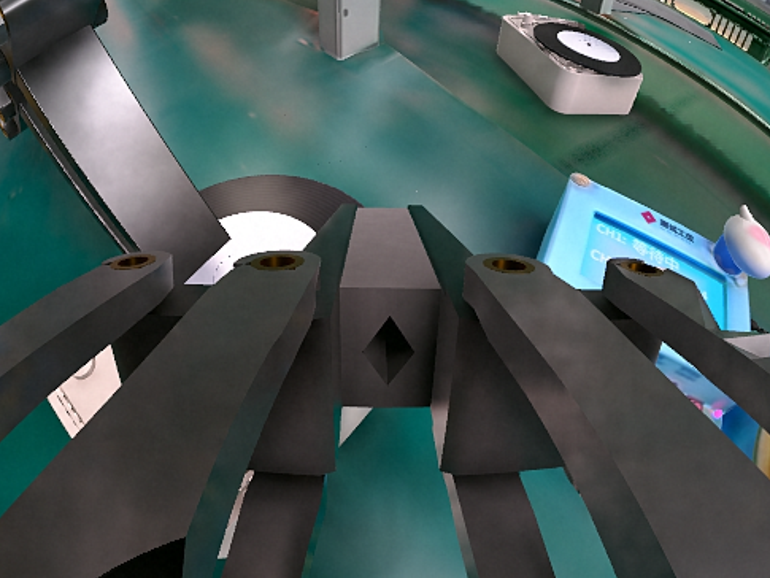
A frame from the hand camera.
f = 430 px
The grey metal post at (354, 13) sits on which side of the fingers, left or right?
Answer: left
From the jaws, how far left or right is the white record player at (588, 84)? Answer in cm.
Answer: right by 17.3 centimeters
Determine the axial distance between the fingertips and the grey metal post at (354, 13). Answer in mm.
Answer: around 248 millimeters
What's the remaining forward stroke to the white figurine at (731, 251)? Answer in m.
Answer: around 0.024 meters
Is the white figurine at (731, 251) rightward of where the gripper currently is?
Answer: yes
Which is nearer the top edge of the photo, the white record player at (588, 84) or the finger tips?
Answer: the white record player at (588, 84)
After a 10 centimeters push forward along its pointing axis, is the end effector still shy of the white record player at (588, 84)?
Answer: yes
